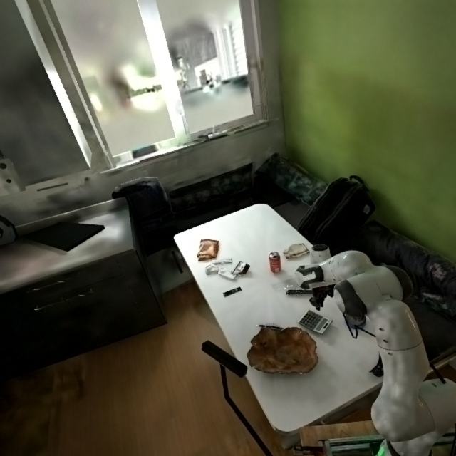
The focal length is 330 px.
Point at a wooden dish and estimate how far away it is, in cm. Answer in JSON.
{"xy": [283, 350], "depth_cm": 152.0}
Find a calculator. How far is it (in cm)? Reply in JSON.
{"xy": [308, 322], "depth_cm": 161.5}
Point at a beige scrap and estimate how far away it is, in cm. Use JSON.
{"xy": [293, 250], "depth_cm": 206.1}
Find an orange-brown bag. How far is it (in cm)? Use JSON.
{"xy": [206, 252], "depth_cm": 217.2}
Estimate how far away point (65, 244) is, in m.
2.23
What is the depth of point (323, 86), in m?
2.40
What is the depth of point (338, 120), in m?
2.37
